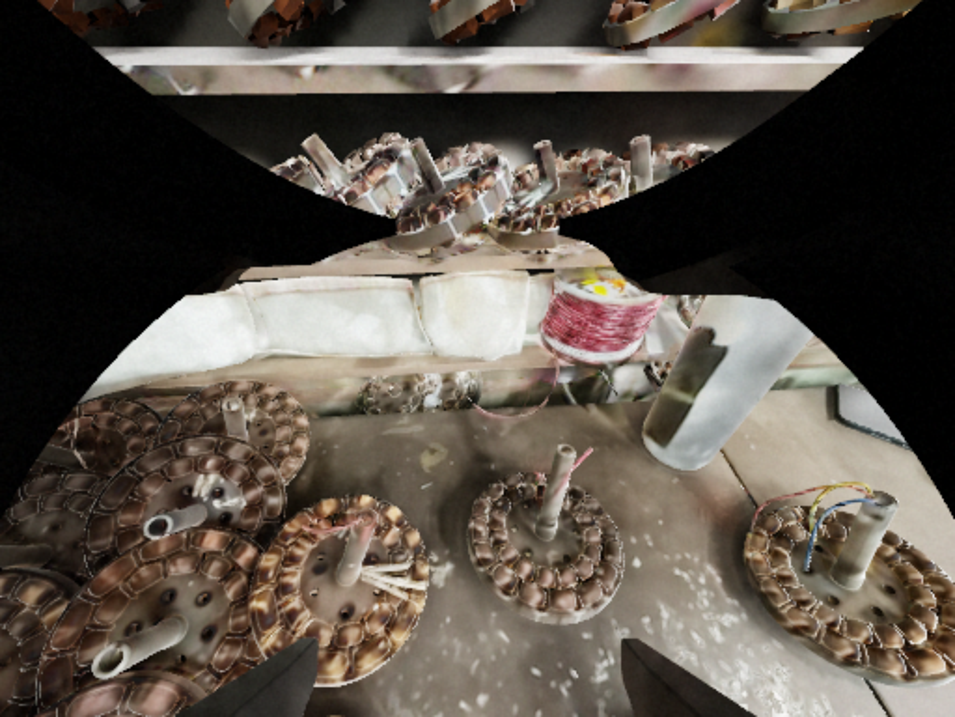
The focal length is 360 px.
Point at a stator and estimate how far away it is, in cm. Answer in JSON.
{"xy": [297, 570], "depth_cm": 28.6}
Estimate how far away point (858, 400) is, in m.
0.468
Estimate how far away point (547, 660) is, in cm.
29.3
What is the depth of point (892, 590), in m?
0.285
